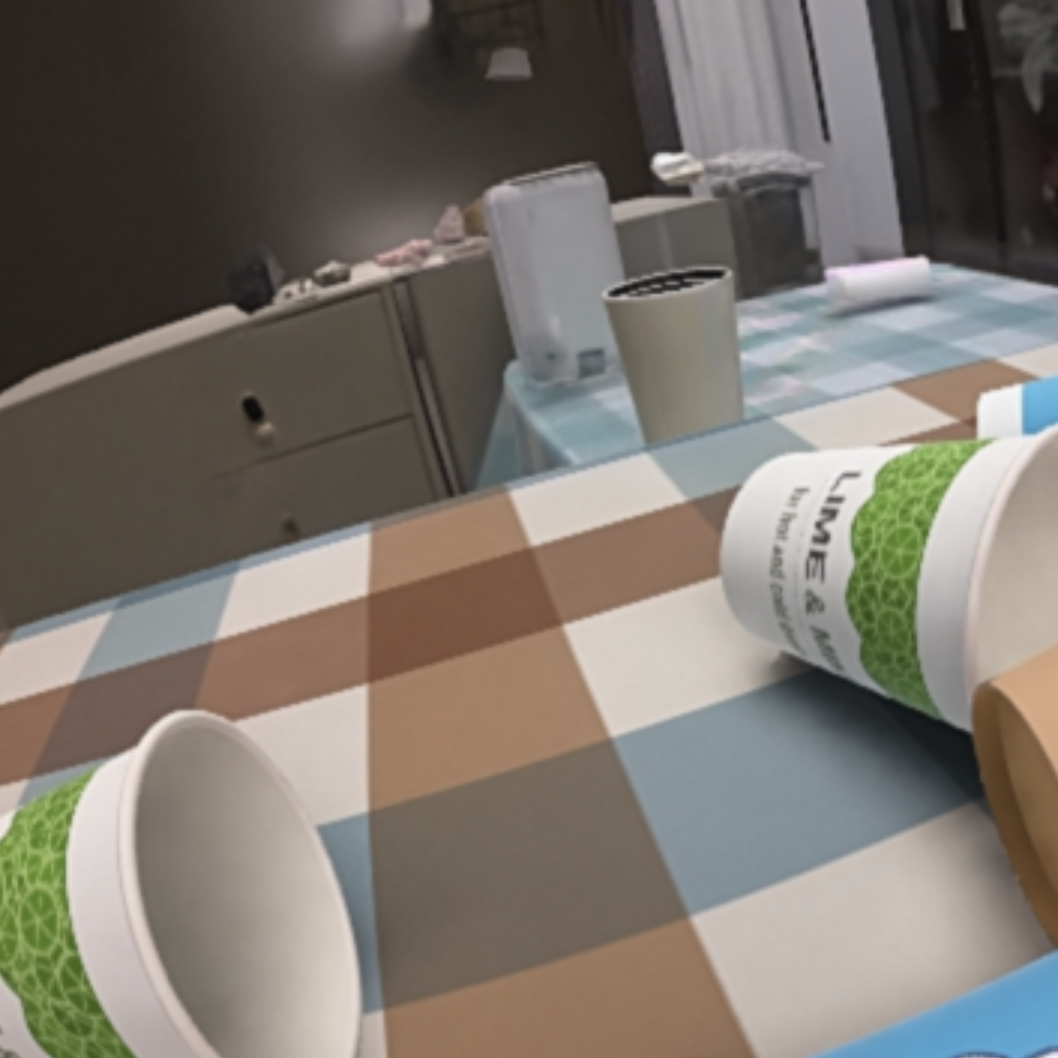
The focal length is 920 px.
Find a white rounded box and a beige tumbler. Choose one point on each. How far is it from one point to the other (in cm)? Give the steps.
White rounded box: at (570, 325), depth ≈ 86.1 cm
Beige tumbler: at (654, 313), depth ≈ 51.5 cm
Gap in the image plane ≈ 11.1 cm
Depth gap = 86.1 - 51.5 = 34.6 cm
Total distance = √(gap in the image plane² + depth gap²) = √(11.1² + 34.6²) = 36.3 cm
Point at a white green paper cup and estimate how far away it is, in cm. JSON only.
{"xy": [70, 969], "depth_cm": 10.2}
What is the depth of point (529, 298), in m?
0.84
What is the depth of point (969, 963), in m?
0.14
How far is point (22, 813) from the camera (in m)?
0.12
